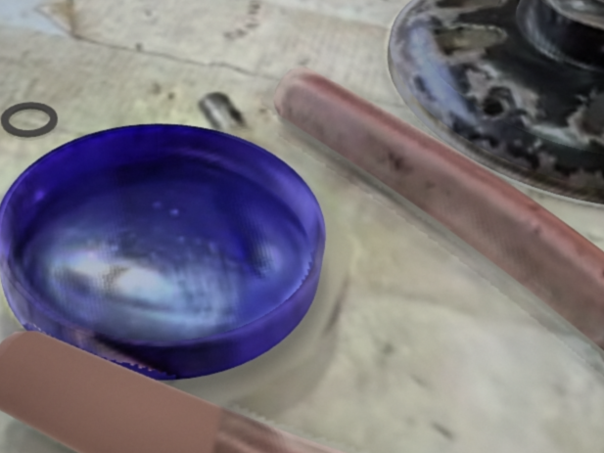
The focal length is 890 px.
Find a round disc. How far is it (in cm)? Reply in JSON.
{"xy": [504, 62], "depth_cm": 26.1}
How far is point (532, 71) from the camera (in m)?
0.257
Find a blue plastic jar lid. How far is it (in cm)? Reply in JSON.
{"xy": [171, 238], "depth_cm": 21.4}
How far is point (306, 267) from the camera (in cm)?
21.2
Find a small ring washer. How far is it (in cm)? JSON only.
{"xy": [7, 125], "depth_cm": 24.0}
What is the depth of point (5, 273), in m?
0.188
